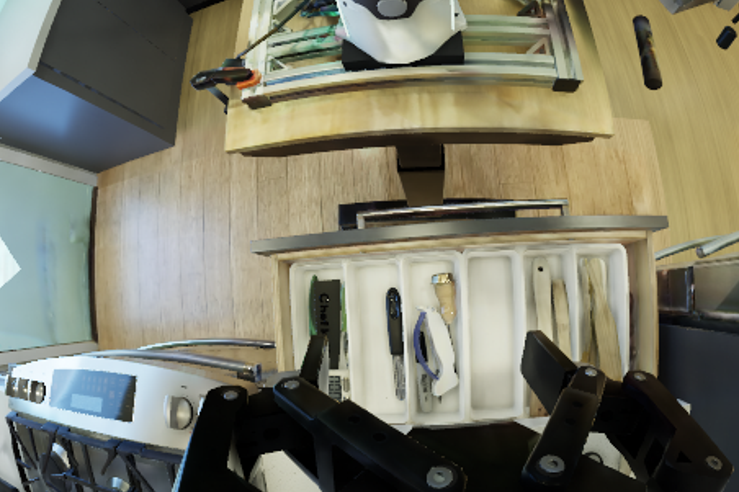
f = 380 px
From the end effector fingertips to point <425, 4> it is 41cm.
The sideways correction needed to align the end effector with point <463, 309> is 13cm right.
The remaining forward travel before the fingers are even with point <463, 309> is 39cm.
